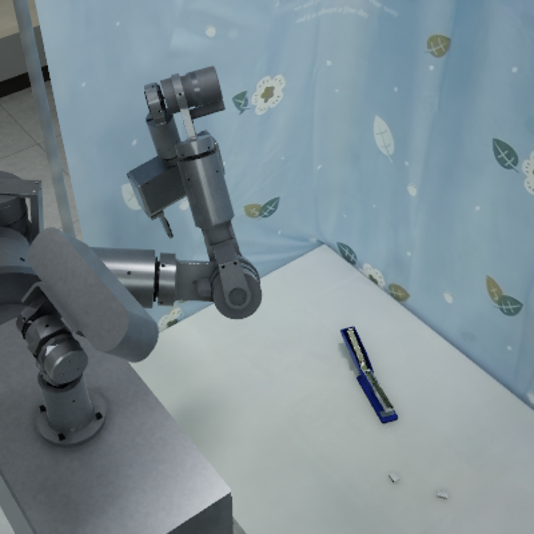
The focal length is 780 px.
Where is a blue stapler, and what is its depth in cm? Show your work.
Position in the image: (351, 335)
Edge pixels: (343, 328), (389, 421)
Span in the image = √((389 - 343)² + (421 - 328)²) = 104 px
Actual span ≈ 22.4 cm
Distance from the camera = focal length · actual span / span in the image = 780 · 22.4 / 104 = 168.0 cm
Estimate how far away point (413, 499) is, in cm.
142.5
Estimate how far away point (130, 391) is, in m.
0.808
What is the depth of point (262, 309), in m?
1.786
